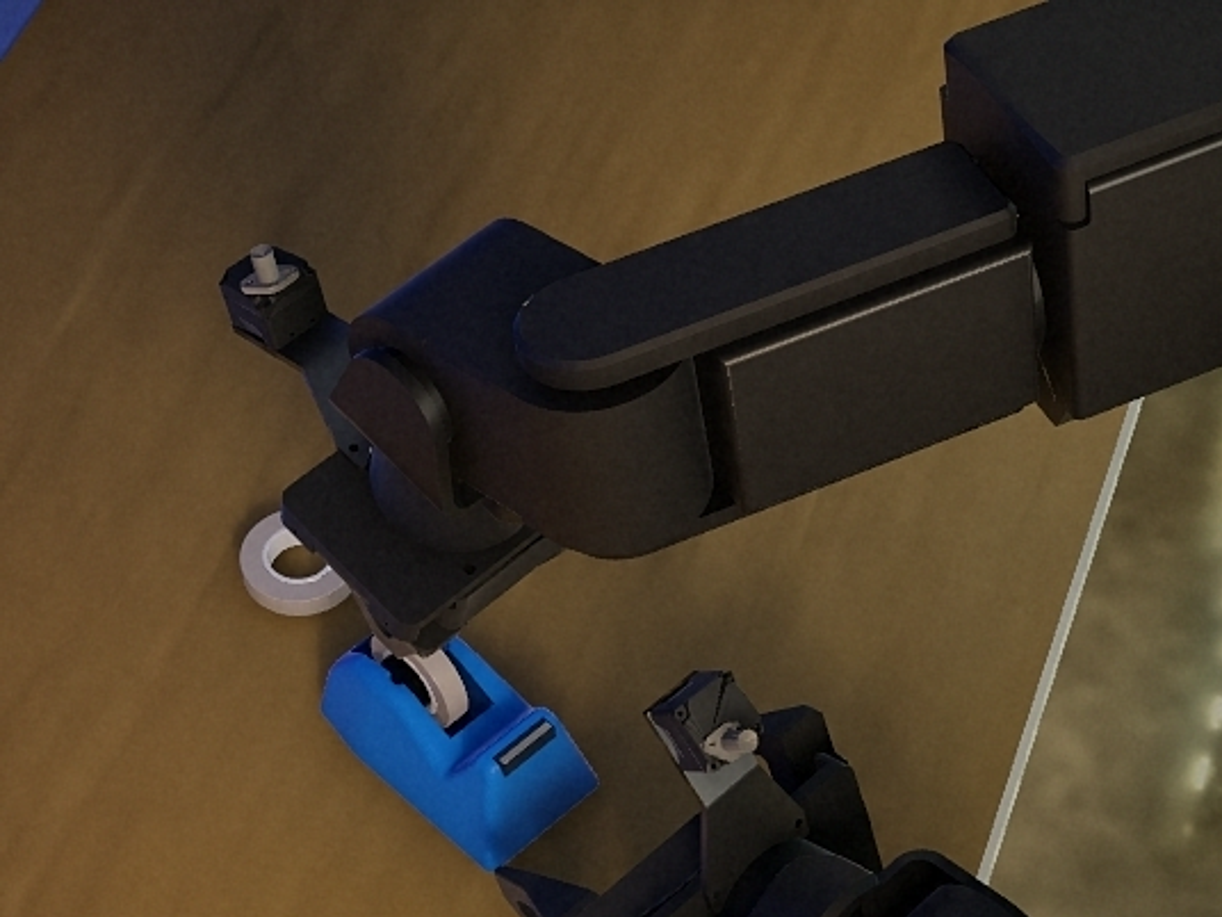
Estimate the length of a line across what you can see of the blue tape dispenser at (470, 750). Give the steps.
Real size ≈ 10.5 cm
Edges: (355, 647), (553, 823)
Apparent size = √((553 - 355)² + (823 - 647)²) = 265 px
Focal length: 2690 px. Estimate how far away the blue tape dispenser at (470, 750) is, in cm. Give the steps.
Distance = focal length · real size / apparent size = 2690 · 10.5 / 265 = 106.6 cm
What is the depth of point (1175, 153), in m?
0.763
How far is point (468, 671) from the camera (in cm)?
103.2
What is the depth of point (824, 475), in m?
0.811
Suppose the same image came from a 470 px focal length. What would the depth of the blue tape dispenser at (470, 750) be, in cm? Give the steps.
Distance = focal length · real size / apparent size = 470 · 10.5 / 265 = 18.6 cm
